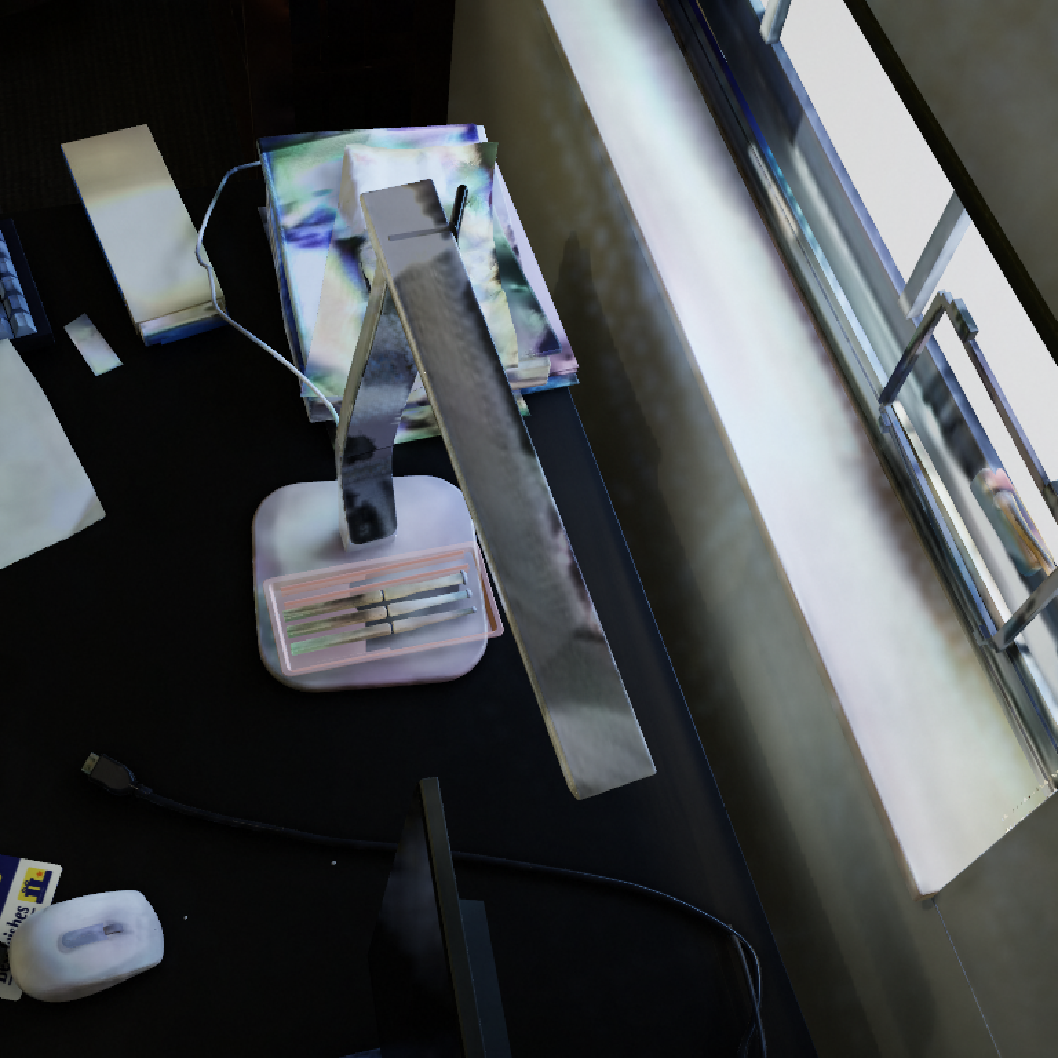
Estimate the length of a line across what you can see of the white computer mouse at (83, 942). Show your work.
Real size ≈ 6.3 cm
Edges: (69, 899), (100, 991)
Size in the image = sqrt((100 - 69)^2 + (991 - 899)^2) = 97 px
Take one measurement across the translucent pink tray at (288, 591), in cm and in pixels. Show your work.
Real size ≈ 17.4 cm
Edges: (271, 629), (490, 586)
Size in the image = sqrt((490 - 271)^2 + (629 - 586)^2) = 223 px
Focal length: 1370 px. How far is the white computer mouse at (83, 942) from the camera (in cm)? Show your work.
Distance from the camera = focal length * real size / size in the image = 1370 * 6.3 / 97 = 89.0 cm
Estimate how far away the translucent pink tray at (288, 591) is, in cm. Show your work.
Distance from the camera = focal length * real size / size in the image = 1370 * 17.4 / 223 = 106.9 cm
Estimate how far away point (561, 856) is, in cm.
99.7
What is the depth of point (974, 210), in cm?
84.9
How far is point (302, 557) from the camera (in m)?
1.092
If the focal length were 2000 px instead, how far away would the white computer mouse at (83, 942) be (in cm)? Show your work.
Distance from the camera = focal length * real size / size in the image = 2000 * 6.3 / 97 = 129.9 cm
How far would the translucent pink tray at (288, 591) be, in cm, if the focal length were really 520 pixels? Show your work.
Distance from the camera = focal length * real size / size in the image = 520 * 17.4 / 223 = 40.6 cm
